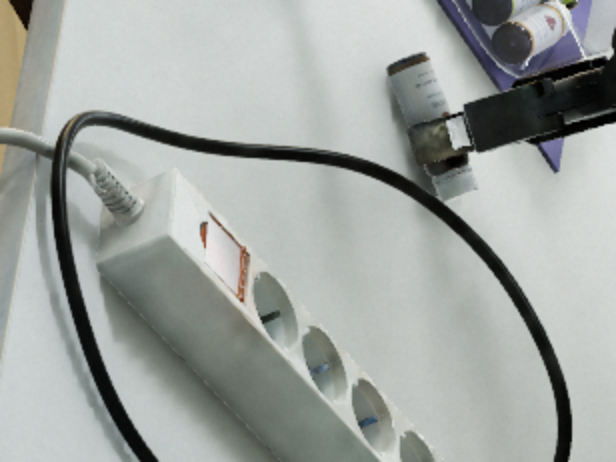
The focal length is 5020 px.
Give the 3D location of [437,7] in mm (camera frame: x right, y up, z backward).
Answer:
(70, 122, -2738)

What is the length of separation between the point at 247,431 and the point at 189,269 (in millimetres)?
110

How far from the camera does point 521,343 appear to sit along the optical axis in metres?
2.666

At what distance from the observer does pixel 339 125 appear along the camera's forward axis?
2570 millimetres

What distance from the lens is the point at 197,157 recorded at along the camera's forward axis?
2.415 metres

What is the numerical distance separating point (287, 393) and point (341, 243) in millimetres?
199

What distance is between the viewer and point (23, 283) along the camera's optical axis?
221.9 centimetres

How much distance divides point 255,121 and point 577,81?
0.590 ft

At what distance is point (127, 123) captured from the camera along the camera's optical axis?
7.626ft

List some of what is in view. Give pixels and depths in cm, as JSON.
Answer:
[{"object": "small bottle", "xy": [411, 93], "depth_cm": 263.0}, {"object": "white power strip", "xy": [221, 321], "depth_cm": 230.2}]

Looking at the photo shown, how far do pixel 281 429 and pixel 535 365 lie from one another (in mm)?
346

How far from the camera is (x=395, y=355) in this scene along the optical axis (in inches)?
99.41

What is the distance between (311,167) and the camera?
2.522 m

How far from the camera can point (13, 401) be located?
217.2cm

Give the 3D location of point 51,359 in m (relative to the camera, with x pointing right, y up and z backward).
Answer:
(-0.113, -0.057, -2.215)
